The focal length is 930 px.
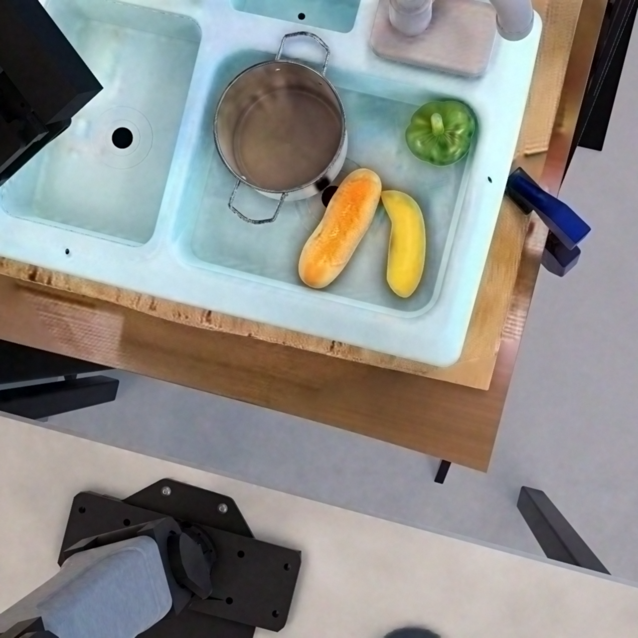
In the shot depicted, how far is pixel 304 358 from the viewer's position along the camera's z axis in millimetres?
754

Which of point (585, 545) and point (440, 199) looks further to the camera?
point (585, 545)

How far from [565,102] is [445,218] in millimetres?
140

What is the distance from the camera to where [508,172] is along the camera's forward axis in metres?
0.649

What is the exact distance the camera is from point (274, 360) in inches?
29.78

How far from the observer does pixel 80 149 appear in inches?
28.82

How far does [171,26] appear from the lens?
2.295 ft

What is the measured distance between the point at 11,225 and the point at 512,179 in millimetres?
379

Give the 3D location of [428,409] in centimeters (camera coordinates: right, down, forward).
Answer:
(8.8, 7.3, 74.4)

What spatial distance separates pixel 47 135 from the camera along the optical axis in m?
0.517

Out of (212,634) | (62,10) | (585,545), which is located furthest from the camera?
(585,545)

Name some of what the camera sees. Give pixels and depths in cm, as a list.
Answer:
- orange brown hot dog bun (342, 224): 69.3 cm
- silver metal pot (256, 136): 72.0 cm
- yellow banana (412, 229): 68.5 cm
- green bell pepper (448, 121): 65.0 cm

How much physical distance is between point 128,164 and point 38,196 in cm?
7.6

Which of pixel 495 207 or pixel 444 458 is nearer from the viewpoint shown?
pixel 495 207

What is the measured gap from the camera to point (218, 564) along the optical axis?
771 millimetres

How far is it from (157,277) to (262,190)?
99 millimetres

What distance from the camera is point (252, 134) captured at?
28.35 inches

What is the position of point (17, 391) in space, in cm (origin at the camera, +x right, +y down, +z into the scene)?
(-37.9, 9.1, 116.3)
